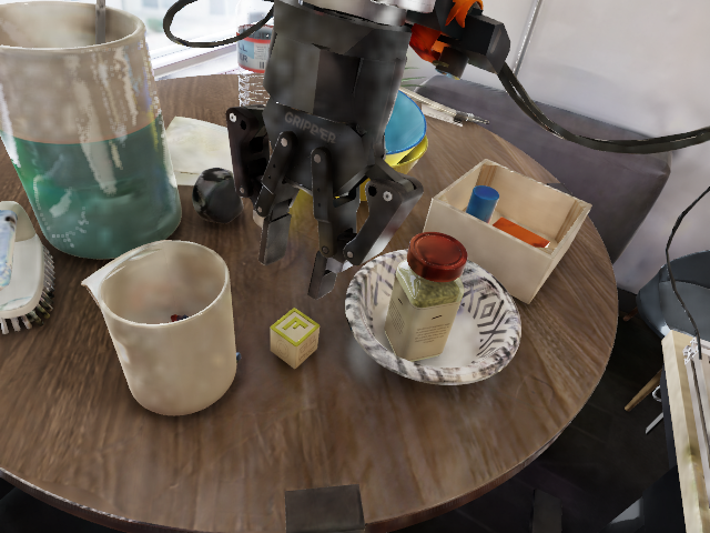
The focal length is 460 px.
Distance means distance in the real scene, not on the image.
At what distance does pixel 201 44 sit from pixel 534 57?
158.0cm

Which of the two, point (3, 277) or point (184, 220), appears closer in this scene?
point (3, 277)

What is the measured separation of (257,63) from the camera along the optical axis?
0.573 meters

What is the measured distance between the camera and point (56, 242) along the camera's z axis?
431 millimetres

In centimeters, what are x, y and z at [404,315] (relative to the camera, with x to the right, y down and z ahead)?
(3.9, 3.9, 36.0)

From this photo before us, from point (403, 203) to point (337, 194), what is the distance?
48mm

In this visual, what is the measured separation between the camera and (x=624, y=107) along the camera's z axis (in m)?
1.584

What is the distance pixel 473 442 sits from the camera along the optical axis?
1.142 feet

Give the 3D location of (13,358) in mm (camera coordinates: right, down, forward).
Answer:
(-262, 70, 355)

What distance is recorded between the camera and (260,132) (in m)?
0.302

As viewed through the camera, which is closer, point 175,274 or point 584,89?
point 175,274

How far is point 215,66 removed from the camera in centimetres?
135.1

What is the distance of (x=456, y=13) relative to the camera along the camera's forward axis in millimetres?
260

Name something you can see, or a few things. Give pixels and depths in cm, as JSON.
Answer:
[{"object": "cream container", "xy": [154, 371], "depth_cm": 29.3}, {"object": "red capped spice bottle", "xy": [422, 299], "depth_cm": 33.7}, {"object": "letter block", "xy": [287, 343], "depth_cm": 36.2}]

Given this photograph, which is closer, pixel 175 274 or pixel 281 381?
pixel 175 274

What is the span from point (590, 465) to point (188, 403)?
1.513 meters

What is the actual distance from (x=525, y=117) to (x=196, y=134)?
1363 millimetres

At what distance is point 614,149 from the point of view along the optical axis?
11.52 inches
